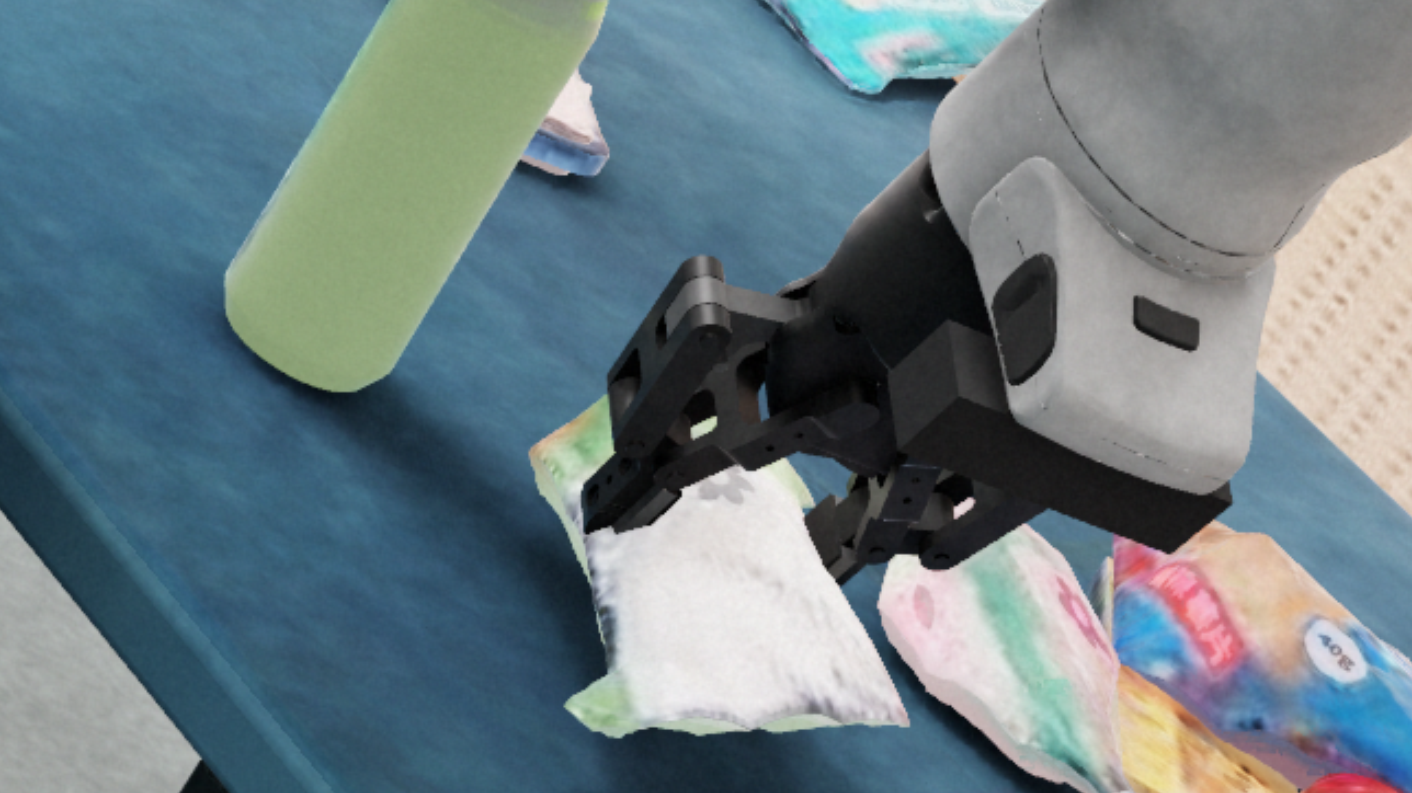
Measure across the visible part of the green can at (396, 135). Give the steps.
Real span ~ 5.6 cm
Edges: (331, 96), (497, 196)
Span in the image = sqrt((497 - 331)**2 + (196 - 96)**2) = 194 px
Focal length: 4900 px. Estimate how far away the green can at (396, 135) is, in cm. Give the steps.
Depth = focal length * real span / span in the image = 4900 * 5.6 / 194 = 141.4 cm
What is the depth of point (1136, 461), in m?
1.231
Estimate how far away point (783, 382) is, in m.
1.321
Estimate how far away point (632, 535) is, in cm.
137.0
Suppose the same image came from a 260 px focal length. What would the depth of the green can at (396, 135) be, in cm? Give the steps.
Depth = focal length * real span / span in the image = 260 * 5.6 / 194 = 7.5 cm
